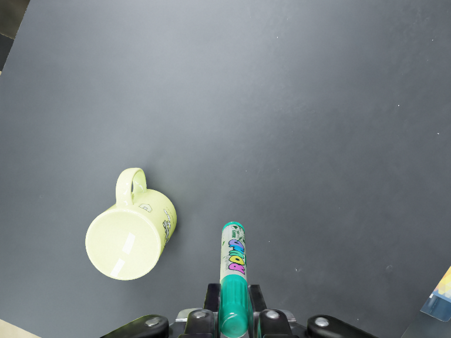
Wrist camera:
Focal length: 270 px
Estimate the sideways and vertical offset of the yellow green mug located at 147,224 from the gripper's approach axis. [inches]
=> 3.5 left / 0.9 up
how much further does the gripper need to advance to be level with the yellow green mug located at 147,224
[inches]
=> 5.7
